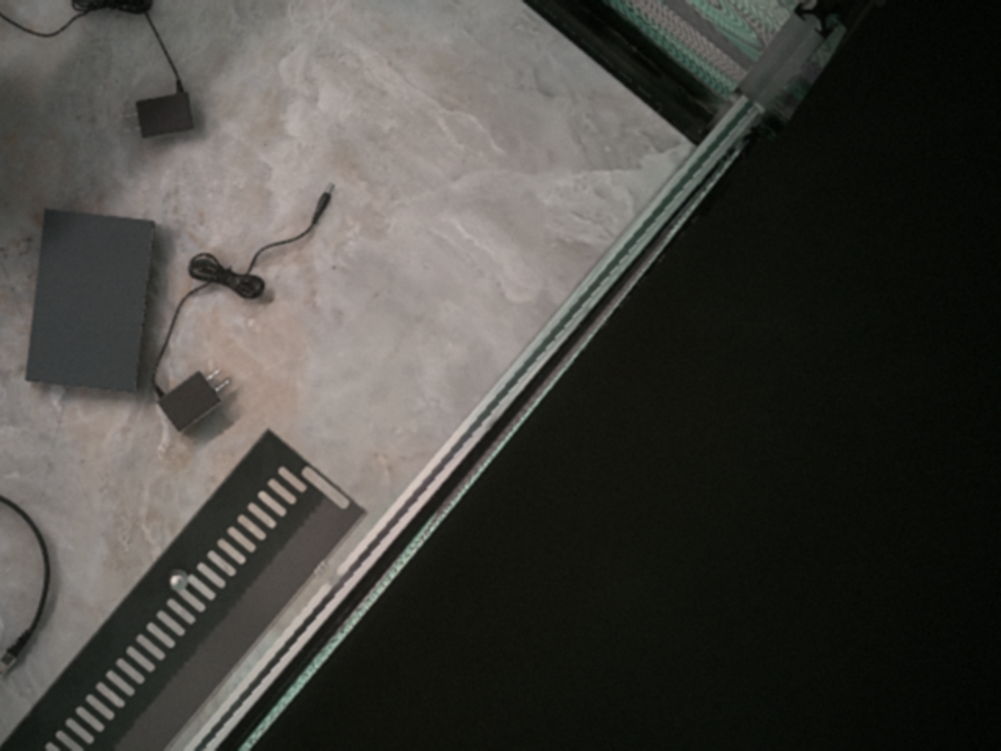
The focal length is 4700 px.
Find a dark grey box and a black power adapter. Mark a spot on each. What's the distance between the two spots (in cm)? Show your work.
Dark grey box: pixel (80, 277), depth ≈ 428.3 cm
Black power adapter: pixel (194, 393), depth ≈ 427.9 cm
Gap in the image plane ≈ 14.8 cm
Depth gap = 428.3 - 427.9 = 0.4 cm
Total distance = sqrt(gap in the image plane^2 + depth gap^2) = sqrt(14.8^2 + 0.4^2) = 14.8 cm
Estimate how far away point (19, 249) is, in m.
4.312
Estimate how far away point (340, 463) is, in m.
4.299
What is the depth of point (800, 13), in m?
3.375
